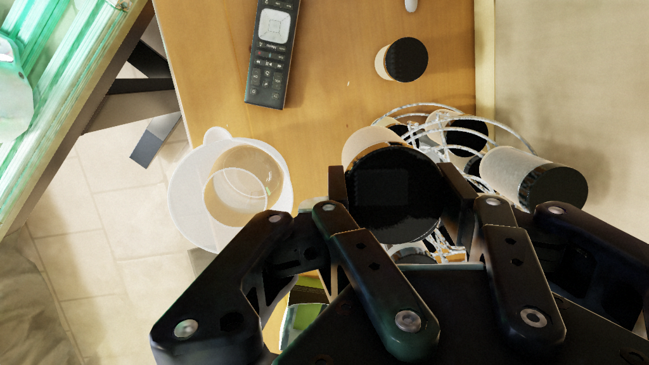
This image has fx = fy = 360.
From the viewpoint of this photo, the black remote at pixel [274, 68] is 434 millimetres away.
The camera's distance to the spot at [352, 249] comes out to 95 millimetres.
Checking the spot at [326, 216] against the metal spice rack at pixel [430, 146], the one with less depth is the spot at [326, 216].
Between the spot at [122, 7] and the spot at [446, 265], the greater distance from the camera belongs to the spot at [122, 7].
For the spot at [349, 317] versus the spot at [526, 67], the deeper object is the spot at [526, 67].
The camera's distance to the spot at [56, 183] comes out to 1421 millimetres.
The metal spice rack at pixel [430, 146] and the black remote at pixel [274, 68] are 226 millimetres apart.
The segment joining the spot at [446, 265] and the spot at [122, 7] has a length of 596 millimetres.
